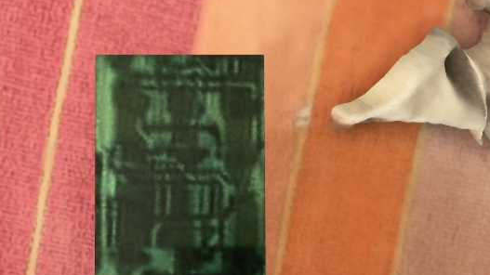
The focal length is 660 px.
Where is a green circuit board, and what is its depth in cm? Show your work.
Location: (167, 144)
Edges: (94, 245), (265, 245)
Apparent span = 265 − 94 = 171 px
True span ≈ 4.0 cm
Distance = focal length × true span / apparent span = 660 × 4.0 / 171 = 15.4 cm
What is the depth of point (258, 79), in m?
0.16
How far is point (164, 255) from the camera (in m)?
0.16
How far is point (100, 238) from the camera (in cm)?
15.6
